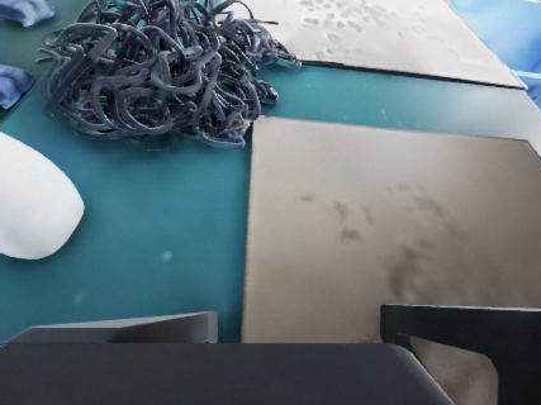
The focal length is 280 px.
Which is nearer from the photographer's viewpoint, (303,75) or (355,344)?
(355,344)

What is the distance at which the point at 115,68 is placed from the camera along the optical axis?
18.4cm

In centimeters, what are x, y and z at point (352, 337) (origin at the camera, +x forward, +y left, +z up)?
(12.4, -3.7, -6.0)

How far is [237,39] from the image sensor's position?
8.24 inches

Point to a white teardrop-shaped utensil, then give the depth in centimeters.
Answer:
(4,193), 10.6 centimeters

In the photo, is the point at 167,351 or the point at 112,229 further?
the point at 112,229

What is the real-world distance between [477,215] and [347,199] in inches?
3.29

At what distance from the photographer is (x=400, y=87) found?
0.263 metres

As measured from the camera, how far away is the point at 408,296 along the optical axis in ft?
0.452

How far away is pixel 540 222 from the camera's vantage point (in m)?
0.177

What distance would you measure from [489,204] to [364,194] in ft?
0.281

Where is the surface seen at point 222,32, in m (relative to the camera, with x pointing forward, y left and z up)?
(0.202, 0.034, 0.123)

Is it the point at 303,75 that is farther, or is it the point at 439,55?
the point at 439,55

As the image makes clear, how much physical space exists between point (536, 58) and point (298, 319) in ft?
3.777

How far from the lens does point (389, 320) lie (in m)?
0.109

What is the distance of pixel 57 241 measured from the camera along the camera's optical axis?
0.436ft

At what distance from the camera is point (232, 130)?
7.46 inches

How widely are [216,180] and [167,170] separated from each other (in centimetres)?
3.0
